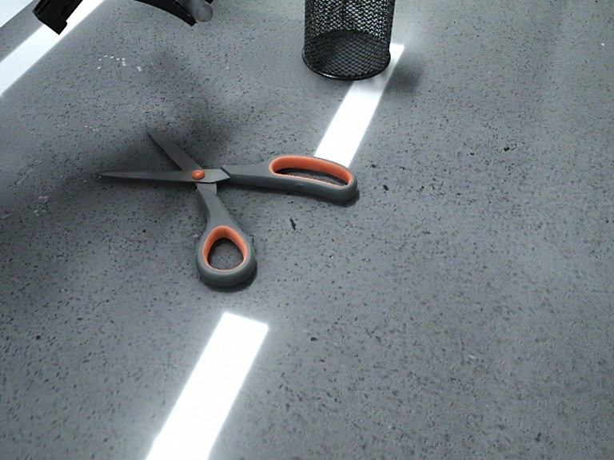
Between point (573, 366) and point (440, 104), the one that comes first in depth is point (573, 366).
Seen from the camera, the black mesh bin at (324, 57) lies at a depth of 67.8 cm.
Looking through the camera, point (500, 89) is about 65.6 cm away.
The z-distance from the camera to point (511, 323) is 47.6 cm.
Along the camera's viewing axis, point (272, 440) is 41.5 cm out.
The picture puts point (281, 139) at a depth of 60.1 cm.
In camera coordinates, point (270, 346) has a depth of 45.9 cm.
